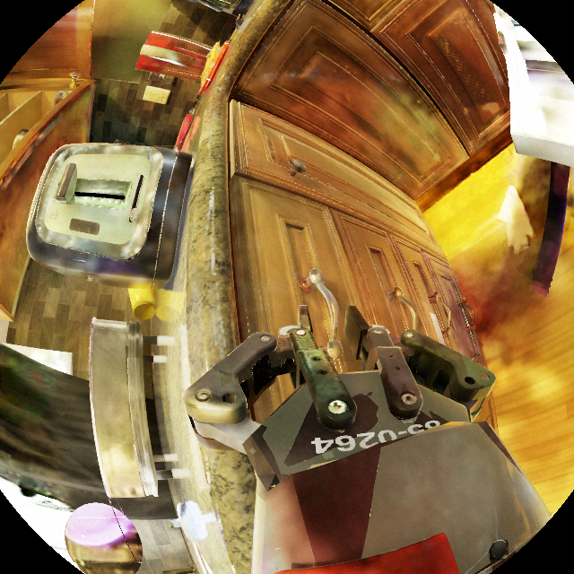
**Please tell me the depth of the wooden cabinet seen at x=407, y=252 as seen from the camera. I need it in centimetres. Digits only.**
47.0

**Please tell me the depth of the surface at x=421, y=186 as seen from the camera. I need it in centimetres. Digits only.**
72.7

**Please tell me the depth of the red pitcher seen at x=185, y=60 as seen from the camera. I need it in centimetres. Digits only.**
42.0

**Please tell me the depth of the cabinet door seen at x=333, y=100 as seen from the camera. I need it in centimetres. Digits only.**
43.6

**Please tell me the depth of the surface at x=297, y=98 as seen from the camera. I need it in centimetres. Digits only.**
42.0

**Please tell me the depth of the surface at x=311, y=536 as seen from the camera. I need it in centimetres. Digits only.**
2.5

